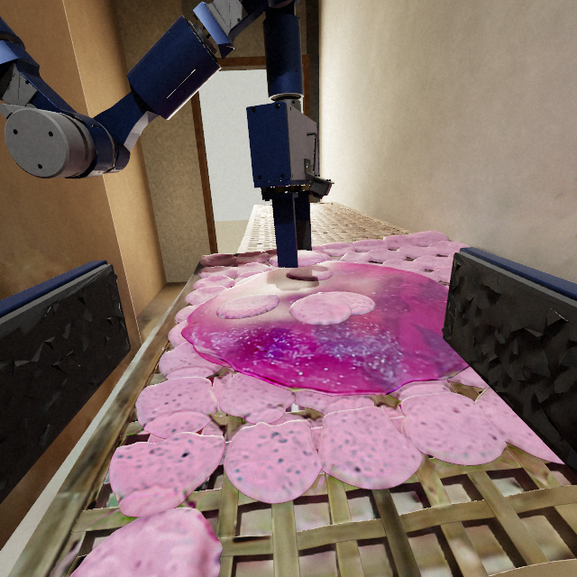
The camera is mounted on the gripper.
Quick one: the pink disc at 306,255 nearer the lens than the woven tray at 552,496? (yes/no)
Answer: no
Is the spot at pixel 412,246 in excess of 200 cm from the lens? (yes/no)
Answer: no
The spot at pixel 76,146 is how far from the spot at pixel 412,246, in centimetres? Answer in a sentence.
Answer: The distance of the spot at pixel 412,246 from the spot at pixel 76,146 is about 66.1 cm.
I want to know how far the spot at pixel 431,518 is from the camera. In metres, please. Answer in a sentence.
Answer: The spot at pixel 431,518 is at a depth of 0.199 m.
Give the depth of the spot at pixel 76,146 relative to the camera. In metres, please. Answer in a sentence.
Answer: Seen from the camera, the spot at pixel 76,146 lies at a depth of 0.327 m.
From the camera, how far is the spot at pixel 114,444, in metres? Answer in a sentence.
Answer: The spot at pixel 114,444 appears at a camera distance of 0.266 m.
